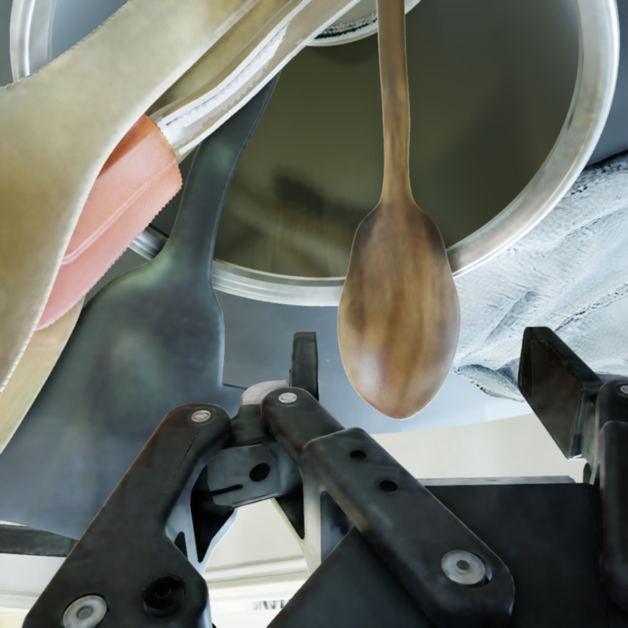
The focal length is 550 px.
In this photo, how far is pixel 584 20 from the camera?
117mm

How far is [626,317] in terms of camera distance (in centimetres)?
48.5

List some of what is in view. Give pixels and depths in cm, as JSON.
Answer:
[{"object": "wooden spoon", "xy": [402, 253], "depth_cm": 17.7}]

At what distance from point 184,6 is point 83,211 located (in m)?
0.057

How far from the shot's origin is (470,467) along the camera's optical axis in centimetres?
103.0

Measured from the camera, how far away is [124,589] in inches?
2.93

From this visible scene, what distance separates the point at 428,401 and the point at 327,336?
35.9 centimetres

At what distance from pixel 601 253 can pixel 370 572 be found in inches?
14.71

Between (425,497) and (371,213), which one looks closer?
(425,497)

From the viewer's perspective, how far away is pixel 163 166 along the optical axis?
0.156 meters

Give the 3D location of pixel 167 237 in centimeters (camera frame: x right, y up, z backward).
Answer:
(-5.0, 2.6, -18.6)

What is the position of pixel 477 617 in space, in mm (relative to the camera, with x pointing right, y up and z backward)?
(20, -37, -66)

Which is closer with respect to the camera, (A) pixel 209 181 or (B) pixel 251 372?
(A) pixel 209 181

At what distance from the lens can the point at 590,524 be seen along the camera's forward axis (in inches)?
3.42

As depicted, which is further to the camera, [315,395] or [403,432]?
[403,432]

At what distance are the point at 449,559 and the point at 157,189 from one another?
12.9 centimetres

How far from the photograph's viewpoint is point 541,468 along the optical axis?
939 mm

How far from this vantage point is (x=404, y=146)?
18.1cm
